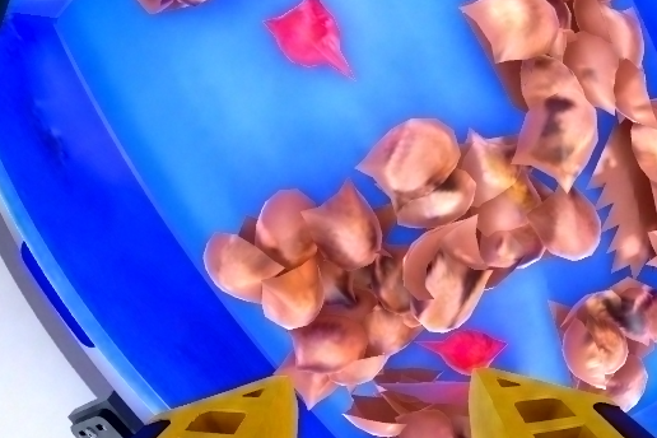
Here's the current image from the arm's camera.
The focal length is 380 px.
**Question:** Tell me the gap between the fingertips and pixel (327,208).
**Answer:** Approx. 6.8 cm

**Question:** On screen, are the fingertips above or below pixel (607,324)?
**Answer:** Below

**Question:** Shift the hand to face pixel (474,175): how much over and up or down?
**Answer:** Right by 3.5 cm, then up by 3.6 cm

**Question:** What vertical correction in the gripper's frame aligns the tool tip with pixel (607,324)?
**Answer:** Down by 2.3 cm

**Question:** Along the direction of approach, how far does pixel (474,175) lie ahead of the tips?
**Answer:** Approx. 7.0 cm

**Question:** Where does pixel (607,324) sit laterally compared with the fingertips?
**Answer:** Right by 10.6 cm

